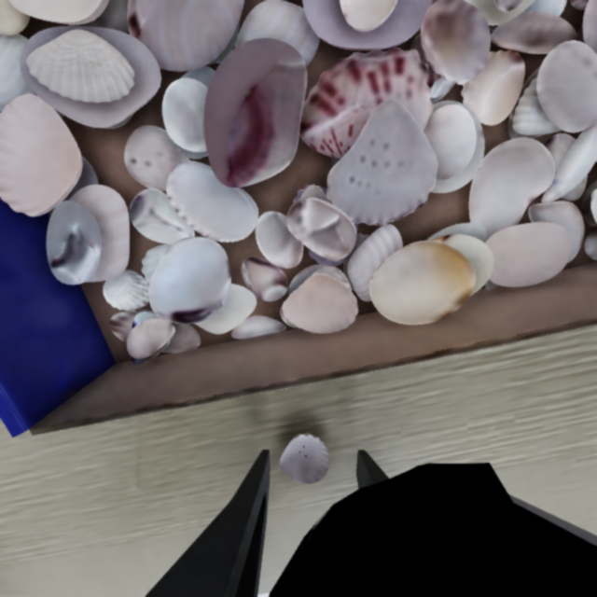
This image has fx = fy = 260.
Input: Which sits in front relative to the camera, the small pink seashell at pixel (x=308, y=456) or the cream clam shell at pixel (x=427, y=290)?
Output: cream clam shell
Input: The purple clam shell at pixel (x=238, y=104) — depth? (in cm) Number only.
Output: 7.5
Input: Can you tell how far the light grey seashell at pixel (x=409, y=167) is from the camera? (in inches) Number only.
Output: 3.1
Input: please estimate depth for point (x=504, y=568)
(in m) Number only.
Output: 0.015
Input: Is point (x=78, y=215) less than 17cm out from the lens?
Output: yes
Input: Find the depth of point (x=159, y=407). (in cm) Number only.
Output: 7.2
